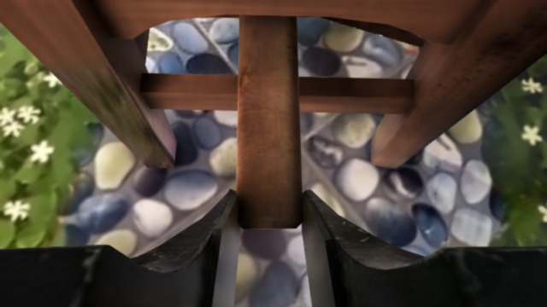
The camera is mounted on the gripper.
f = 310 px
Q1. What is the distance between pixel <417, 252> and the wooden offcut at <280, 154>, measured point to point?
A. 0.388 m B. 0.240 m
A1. B

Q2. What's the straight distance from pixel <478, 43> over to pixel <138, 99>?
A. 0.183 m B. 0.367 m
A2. A

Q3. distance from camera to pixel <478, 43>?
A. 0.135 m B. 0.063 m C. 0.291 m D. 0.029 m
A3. A

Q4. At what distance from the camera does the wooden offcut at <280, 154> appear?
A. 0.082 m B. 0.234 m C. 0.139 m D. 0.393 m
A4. C

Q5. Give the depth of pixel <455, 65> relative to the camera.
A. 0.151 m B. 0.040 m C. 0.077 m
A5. A

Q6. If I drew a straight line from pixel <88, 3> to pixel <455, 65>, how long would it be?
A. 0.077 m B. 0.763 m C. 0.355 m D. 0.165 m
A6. D

